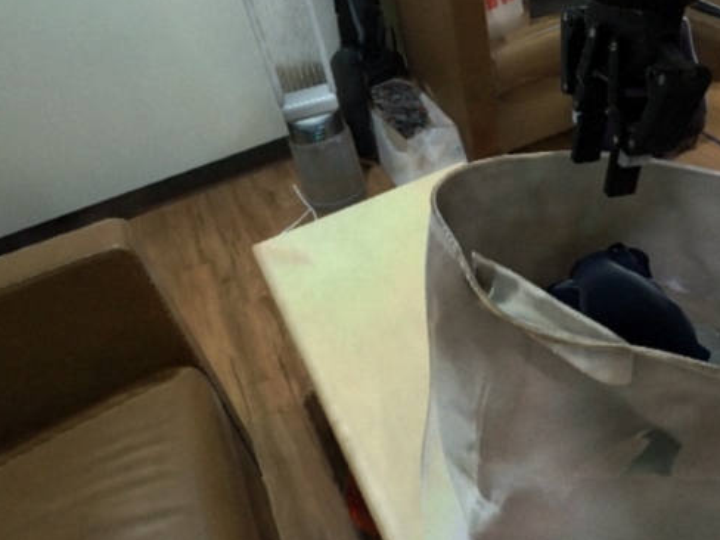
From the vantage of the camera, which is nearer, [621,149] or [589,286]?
[621,149]

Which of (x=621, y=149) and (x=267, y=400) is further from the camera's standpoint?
(x=267, y=400)

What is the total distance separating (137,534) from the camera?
0.828m

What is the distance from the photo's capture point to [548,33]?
186.5 cm

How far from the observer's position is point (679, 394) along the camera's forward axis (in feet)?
1.396

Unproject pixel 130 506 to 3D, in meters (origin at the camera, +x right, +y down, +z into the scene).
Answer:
(-0.293, 0.306, 0.863)

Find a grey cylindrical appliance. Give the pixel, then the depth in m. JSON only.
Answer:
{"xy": [334, 174], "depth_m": 2.102}

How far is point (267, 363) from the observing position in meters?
1.692

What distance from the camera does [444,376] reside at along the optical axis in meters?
0.577

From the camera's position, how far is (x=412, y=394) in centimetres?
91.7

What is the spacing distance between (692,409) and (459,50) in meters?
1.569

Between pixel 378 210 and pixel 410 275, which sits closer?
pixel 410 275

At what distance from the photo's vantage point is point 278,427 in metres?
1.518

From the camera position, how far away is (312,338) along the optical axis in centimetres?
106.2

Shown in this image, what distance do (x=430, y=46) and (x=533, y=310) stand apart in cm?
176.2

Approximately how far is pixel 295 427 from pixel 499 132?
44.60 inches

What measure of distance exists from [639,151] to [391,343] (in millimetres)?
684

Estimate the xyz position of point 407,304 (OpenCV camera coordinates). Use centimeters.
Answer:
(8.3, 5.8, 106.8)
